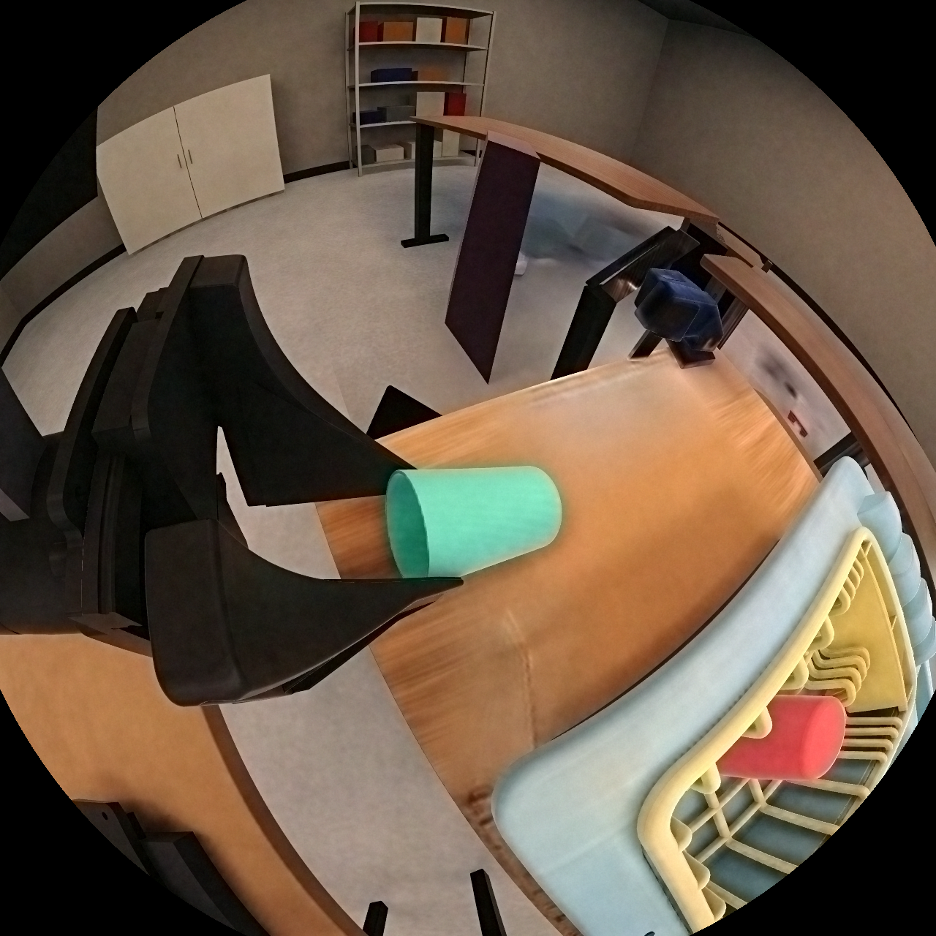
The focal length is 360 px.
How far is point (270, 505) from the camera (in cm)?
13.4
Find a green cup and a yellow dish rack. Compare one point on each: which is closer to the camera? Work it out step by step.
Green cup: pixel (511, 512), depth: about 13.8 cm
Yellow dish rack: pixel (842, 602), depth: about 8.0 cm
Compare the depths: 8.0 < 13.8
Closer to the camera: yellow dish rack
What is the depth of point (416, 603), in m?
0.121
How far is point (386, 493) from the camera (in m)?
0.154
